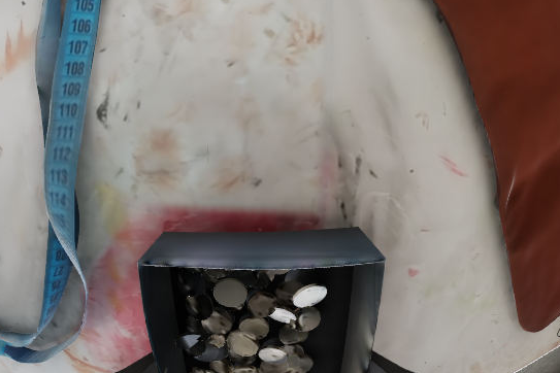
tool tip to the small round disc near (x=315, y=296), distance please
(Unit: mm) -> About 39 millimetres.
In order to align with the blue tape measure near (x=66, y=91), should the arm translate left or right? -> Left.
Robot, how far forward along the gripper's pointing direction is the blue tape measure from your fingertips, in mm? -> About 19 millimetres.
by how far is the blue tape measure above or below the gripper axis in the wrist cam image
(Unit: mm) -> Up: 119 millimetres.
